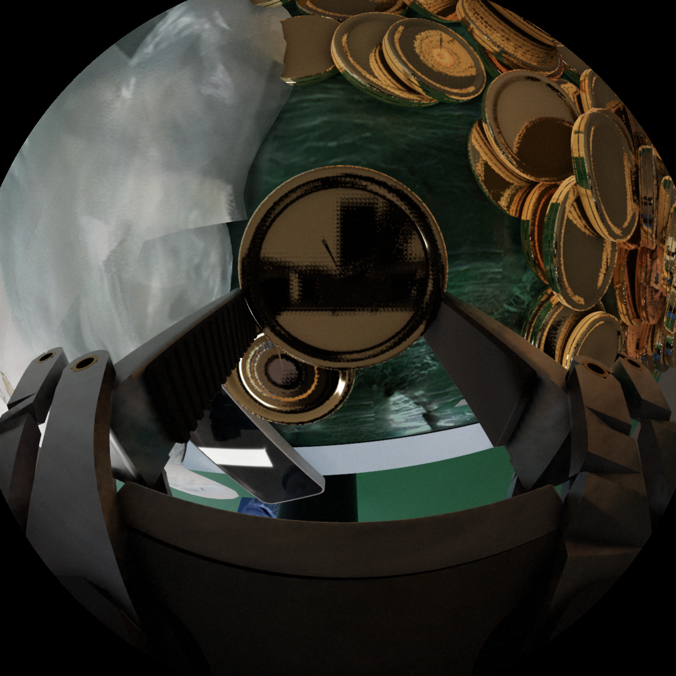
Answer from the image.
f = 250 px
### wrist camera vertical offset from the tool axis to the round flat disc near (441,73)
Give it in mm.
up by 126mm

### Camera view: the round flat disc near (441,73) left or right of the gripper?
right

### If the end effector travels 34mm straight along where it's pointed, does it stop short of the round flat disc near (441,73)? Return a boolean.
false

